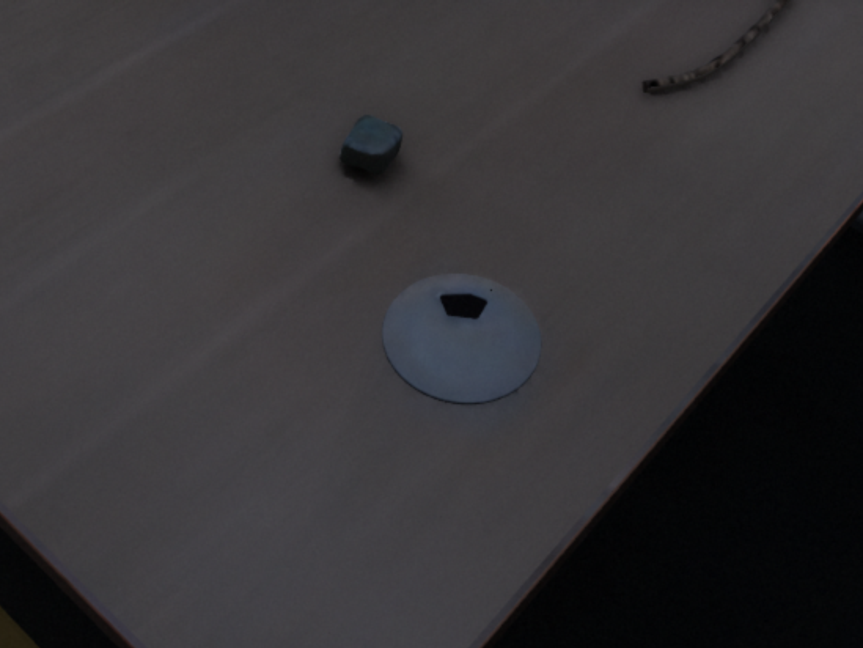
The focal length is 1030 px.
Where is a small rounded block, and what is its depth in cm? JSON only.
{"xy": [374, 151], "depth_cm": 53.3}
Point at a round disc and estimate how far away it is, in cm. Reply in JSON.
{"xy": [500, 334], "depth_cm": 49.5}
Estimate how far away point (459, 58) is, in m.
0.62
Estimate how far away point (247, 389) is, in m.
0.47
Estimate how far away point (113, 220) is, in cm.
52.3
